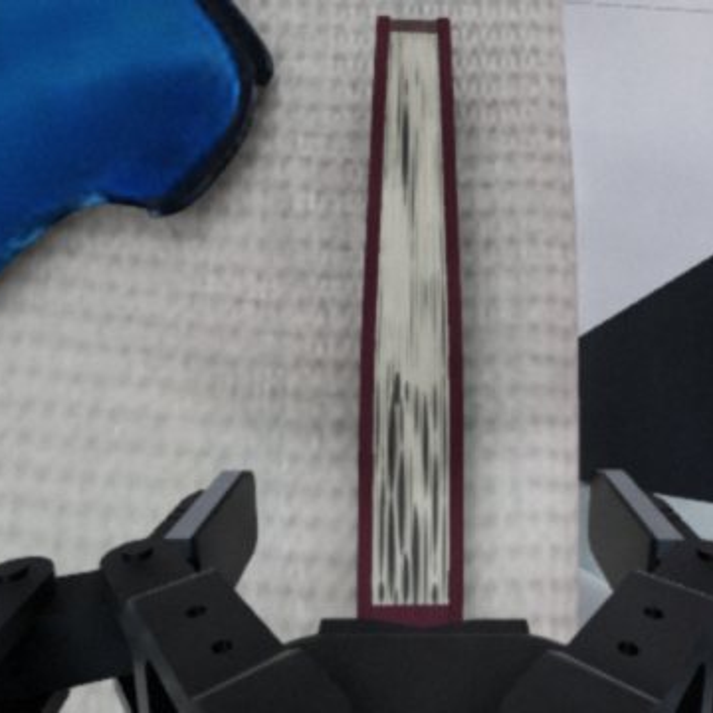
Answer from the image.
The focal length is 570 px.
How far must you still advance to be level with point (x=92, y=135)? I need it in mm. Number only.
65
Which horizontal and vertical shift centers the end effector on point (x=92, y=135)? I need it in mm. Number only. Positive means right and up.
-113, 102
